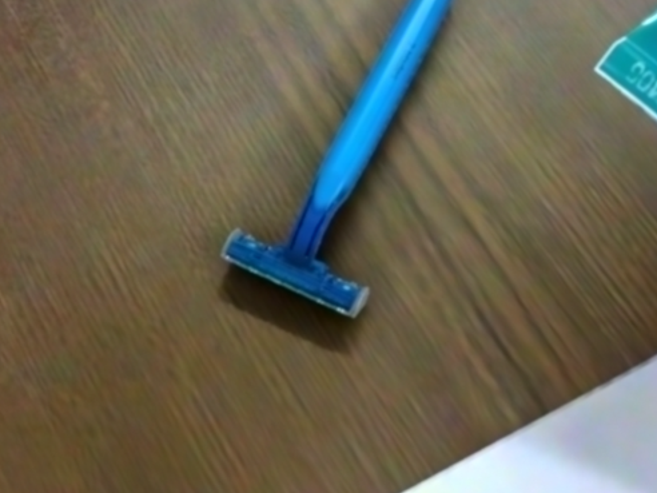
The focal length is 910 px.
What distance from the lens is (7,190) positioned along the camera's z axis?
29.0 cm

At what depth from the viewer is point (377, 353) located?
0.267 meters

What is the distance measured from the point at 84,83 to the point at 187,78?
0.110ft

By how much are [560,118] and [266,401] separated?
4.89 inches

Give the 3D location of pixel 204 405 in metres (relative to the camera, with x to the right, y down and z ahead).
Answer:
(-0.035, 0.045, 0.267)

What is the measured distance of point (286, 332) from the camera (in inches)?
10.65

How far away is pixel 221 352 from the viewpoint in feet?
0.888

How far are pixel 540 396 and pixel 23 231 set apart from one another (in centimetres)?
16.3

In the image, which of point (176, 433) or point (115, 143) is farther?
point (115, 143)

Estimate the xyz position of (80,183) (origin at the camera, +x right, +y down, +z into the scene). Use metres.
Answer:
(-0.077, -0.020, 0.289)

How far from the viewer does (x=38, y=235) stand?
285 mm

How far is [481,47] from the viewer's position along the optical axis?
0.289 metres

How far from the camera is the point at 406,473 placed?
10.13 inches

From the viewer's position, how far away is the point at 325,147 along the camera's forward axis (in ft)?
0.934

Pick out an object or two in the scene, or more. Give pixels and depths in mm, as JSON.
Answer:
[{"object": "blue razor", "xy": [421, 12], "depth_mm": 278}]

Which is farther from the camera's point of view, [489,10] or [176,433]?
[489,10]

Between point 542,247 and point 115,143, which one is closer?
point 542,247

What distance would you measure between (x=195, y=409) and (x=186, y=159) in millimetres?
77
